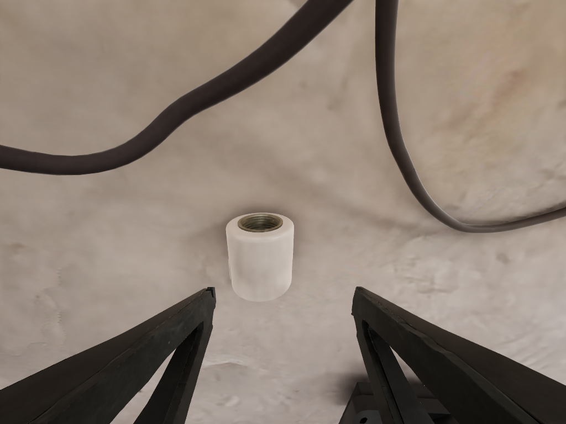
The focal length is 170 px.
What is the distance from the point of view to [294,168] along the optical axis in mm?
120

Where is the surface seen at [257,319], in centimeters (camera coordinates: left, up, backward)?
(2.4, -10.3, -16.5)

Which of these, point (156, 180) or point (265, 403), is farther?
point (265, 403)

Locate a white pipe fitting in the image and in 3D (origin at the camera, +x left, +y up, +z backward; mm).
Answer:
(270, 267), at (7, -31, -96)

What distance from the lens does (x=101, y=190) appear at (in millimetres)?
121

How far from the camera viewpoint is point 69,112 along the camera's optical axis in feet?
0.345

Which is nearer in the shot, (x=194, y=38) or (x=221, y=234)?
(x=194, y=38)

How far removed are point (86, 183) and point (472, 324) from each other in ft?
1.175

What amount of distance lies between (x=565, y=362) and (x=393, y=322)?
0.359m

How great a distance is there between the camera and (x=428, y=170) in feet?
0.404

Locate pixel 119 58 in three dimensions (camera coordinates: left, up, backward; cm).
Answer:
(9.2, 8.7, -9.7)

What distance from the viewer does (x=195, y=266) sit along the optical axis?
0.144 meters

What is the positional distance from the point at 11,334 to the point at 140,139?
267 mm

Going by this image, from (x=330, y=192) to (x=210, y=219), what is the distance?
0.091 m

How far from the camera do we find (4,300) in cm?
14.9

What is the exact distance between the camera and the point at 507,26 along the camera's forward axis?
0.321 ft

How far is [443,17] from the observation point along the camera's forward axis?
0.314 feet
